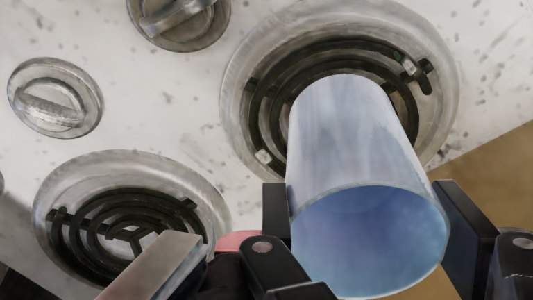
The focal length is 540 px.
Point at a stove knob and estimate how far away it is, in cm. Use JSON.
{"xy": [62, 109], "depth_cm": 29.6}
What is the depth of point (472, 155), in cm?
32.8
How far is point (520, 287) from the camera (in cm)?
9.5
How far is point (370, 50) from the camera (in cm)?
26.9
